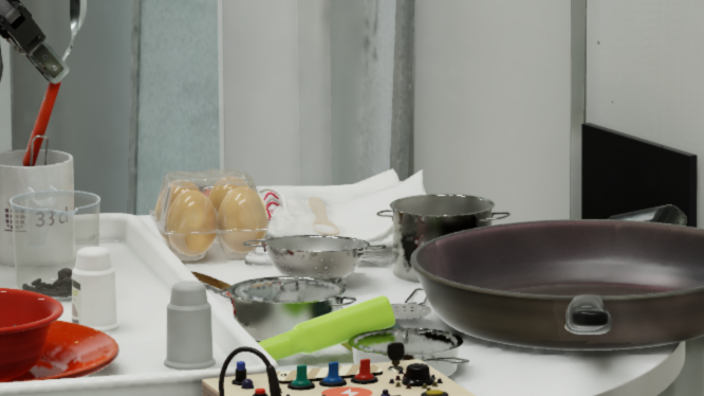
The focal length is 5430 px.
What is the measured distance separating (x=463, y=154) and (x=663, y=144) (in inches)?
16.21

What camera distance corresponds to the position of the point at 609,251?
495.9 cm

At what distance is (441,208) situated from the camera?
504.1 centimetres

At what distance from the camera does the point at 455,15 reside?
594.9 cm

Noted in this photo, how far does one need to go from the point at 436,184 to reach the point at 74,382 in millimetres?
1576

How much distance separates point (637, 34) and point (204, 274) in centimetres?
79.7

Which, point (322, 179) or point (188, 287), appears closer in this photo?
point (188, 287)

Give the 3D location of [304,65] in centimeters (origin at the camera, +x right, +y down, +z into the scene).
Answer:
(-5.2, -14.6, 597.6)

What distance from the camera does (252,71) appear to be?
605.4 cm

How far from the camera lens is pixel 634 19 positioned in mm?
5626

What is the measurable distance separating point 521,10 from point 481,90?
130 millimetres

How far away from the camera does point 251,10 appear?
6040 mm

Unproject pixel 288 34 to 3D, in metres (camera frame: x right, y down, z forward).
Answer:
(-0.070, -0.180, 5.979)

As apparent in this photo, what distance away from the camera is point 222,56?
610.2cm

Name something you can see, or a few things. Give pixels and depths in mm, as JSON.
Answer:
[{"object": "dark frying pan", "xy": [630, 293], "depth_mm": 4900}, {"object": "white shaker", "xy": [92, 287], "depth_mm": 4764}]

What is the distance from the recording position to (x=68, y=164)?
5029 millimetres
